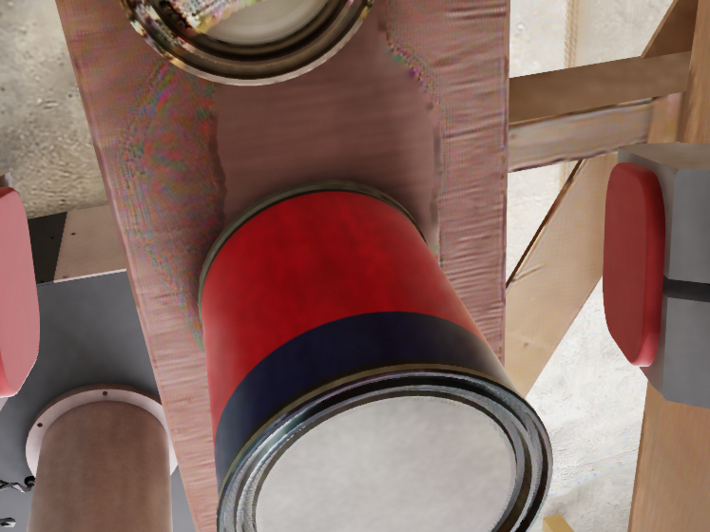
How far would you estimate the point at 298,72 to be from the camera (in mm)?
223

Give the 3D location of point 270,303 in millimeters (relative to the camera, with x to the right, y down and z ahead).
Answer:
(-28, 13, 264)

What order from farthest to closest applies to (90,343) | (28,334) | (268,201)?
1. (90,343)
2. (268,201)
3. (28,334)

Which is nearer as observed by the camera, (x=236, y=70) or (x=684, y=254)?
(x=684, y=254)

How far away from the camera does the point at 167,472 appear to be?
945 millimetres

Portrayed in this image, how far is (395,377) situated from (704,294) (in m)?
0.115

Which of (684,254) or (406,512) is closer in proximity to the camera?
(684,254)

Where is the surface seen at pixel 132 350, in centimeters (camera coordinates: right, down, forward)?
(-27.1, 10.2, 95.6)

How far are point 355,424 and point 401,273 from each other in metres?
0.063

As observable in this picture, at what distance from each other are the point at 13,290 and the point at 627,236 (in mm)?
98

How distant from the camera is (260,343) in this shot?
251 millimetres

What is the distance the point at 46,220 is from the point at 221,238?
2.602 feet

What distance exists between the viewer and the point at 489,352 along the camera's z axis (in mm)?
254

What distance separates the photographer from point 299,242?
287 millimetres

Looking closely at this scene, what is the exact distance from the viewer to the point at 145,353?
96.2 cm

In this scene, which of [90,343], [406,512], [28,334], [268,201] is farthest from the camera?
[90,343]

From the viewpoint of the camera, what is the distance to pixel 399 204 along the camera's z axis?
337 mm

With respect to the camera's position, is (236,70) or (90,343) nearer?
(236,70)

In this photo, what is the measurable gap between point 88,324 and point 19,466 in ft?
0.755

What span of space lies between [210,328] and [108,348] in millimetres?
698

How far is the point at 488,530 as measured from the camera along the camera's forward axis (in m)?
0.263

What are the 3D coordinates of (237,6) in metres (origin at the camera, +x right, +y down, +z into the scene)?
(-0.032, -0.071, 0.214)

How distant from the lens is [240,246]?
1.006ft
